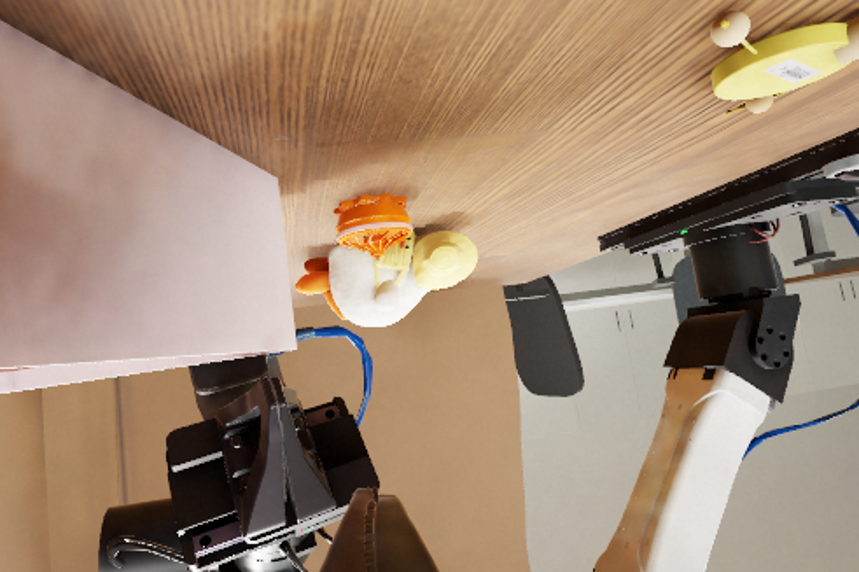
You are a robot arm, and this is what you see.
Question: State the gripper-frame displacement from the fingertips to the open container near (9, 207).
A) right: 4 inches, down: 1 inch, forward: 3 inches B) right: 4 inches, up: 1 inch, forward: 3 inches C) left: 4 inches, up: 1 inch, forward: 3 inches D) left: 4 inches, down: 1 inch, forward: 3 inches
Answer: C

Question: State the gripper-frame displacement from the fingertips to the yellow rattle drum near (786, 65).
A) left: 6 inches, up: 3 inches, forward: 6 inches B) left: 6 inches, down: 3 inches, forward: 6 inches C) right: 6 inches, down: 3 inches, forward: 6 inches D) right: 6 inches, up: 3 inches, forward: 6 inches
Answer: D

Question: State the gripper-frame displacement from the fingertips to the point at (23, 322).
A) left: 3 inches, up: 0 inches, forward: 2 inches B) right: 3 inches, up: 0 inches, forward: 2 inches
Answer: A

